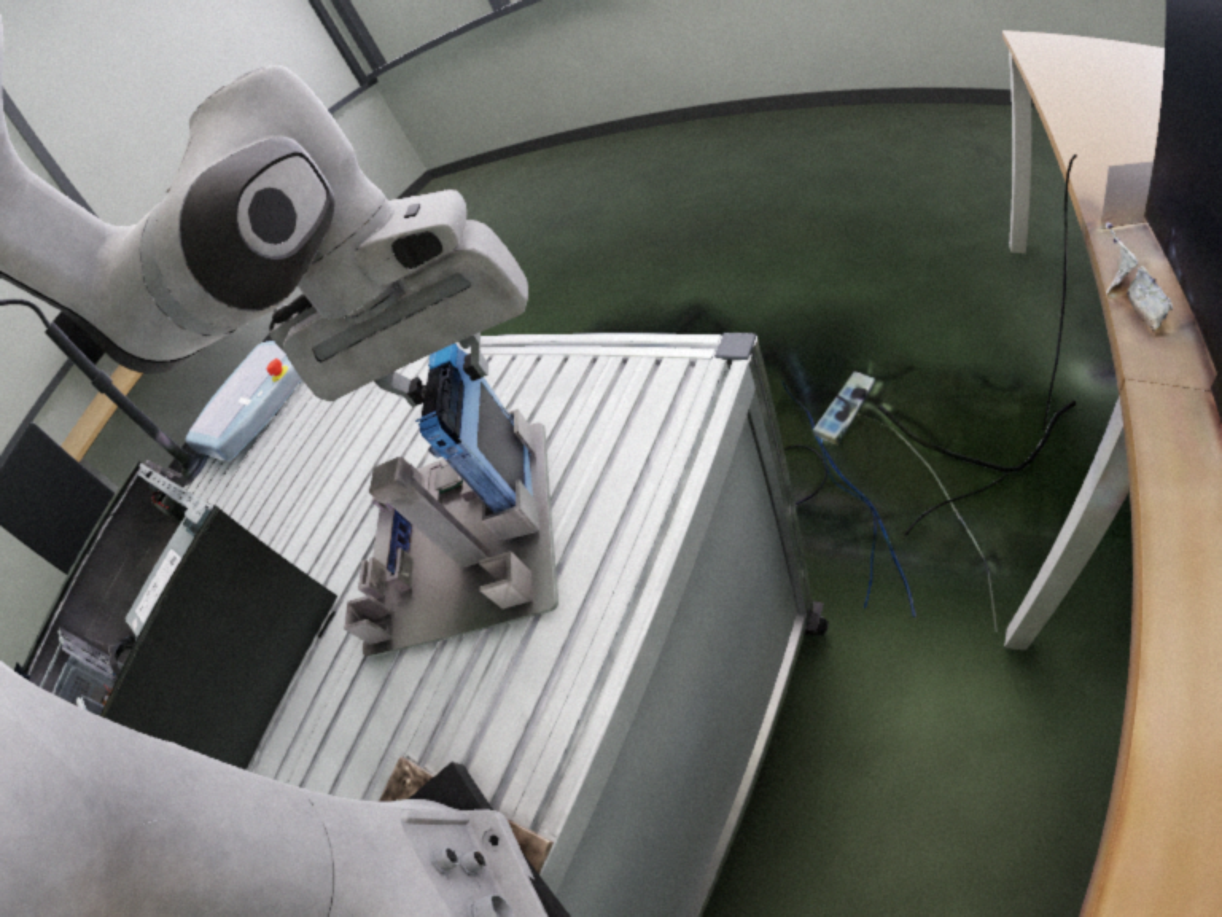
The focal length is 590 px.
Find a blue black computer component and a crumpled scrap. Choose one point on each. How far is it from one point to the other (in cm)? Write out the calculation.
Blue black computer component: at (492, 452), depth ≈ 49.2 cm
Crumpled scrap: at (1149, 300), depth ≈ 44.1 cm
Difference across the image ≈ 72.3 cm
Depth difference = 49.2 - 44.1 = 5.1 cm
Distance = √(difference across the image² + depth difference²) = √(72.3² + 5.1²) = 72.5 cm
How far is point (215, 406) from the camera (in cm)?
93.7
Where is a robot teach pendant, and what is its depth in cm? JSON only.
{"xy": [236, 398], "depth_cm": 91.3}
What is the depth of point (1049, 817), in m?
0.72
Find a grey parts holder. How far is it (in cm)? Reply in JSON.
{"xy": [449, 591], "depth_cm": 51.5}
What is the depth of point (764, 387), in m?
0.62
